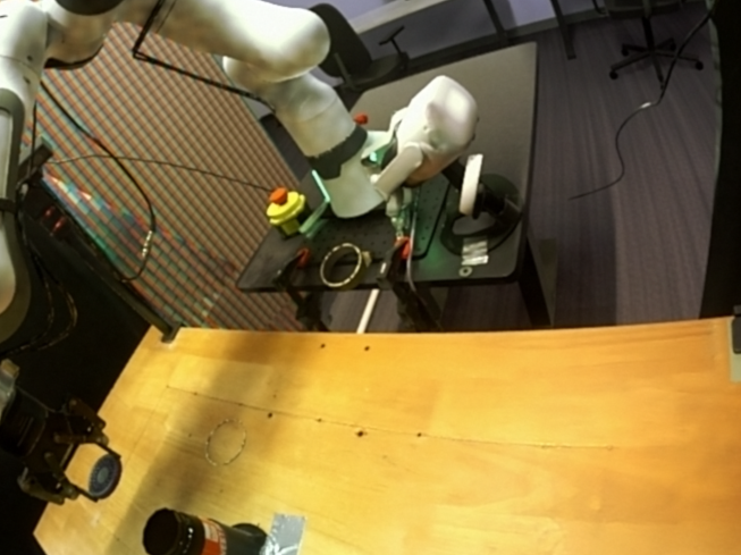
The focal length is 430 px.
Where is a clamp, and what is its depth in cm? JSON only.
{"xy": [390, 267], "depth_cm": 65.3}
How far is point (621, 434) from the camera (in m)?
0.333
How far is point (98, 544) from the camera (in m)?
0.548
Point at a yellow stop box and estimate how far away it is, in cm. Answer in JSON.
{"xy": [280, 211], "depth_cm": 92.7}
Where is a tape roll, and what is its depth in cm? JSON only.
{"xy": [344, 247], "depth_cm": 76.9}
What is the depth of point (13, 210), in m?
0.321
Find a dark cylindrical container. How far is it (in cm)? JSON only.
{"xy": [178, 537], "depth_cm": 34.8}
